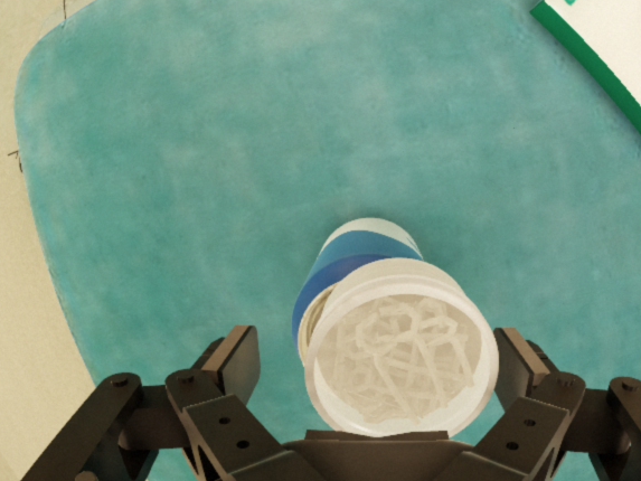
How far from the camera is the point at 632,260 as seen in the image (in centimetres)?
23.7

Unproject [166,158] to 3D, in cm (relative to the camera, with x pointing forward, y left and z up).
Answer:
(26.4, 10.6, 5.6)

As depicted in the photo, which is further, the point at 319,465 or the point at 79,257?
the point at 79,257

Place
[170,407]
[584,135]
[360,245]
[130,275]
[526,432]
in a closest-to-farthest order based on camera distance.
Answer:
[526,432] < [170,407] < [360,245] < [584,135] < [130,275]

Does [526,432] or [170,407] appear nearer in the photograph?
[526,432]

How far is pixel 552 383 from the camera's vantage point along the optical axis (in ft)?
0.296

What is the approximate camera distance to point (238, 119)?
0.828ft

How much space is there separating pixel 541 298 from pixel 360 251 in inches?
6.54

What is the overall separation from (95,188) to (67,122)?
5.9cm

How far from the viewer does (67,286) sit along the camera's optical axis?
0.972 ft

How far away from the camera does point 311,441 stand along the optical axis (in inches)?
3.10

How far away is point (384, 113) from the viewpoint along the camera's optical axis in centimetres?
24.1

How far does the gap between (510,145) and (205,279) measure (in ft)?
0.726

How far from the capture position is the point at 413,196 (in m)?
0.249

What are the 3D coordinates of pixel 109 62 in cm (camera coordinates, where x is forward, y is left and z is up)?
(25.4, 15.6, 12.9)

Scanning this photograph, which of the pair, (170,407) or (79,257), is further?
(79,257)

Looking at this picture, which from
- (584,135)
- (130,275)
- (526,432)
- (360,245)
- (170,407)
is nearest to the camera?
(526,432)

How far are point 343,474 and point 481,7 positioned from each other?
263mm

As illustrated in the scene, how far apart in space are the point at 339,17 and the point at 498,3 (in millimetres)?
103

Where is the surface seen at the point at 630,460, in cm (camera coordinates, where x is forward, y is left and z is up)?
(6.5, -7.0, -5.0)

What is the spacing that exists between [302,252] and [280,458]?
205 mm

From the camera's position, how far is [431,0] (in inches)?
8.73

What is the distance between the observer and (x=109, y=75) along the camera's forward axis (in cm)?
25.6
